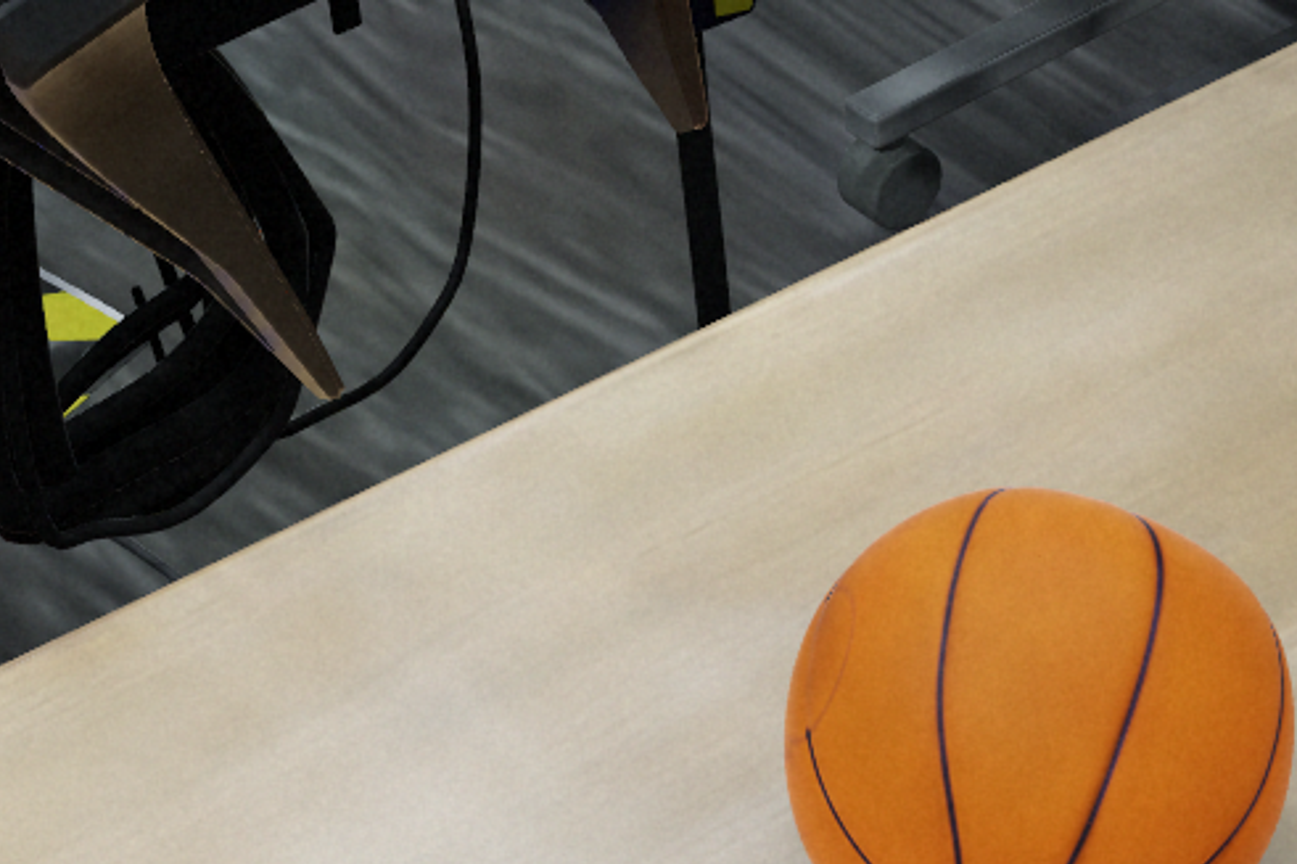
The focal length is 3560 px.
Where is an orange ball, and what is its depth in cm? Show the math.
Location: (1020, 730)
Edges: (795, 658), (1278, 819)
Size in the image = √((1278 - 795)² + (819 - 658)²) = 509 px
Real size ≈ 8.6 cm
Depth = focal length · real size / size in the image = 3560 · 8.6 / 509 = 60.1 cm
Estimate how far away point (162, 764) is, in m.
0.714
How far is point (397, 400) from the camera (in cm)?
241.4
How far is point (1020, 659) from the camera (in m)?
0.588
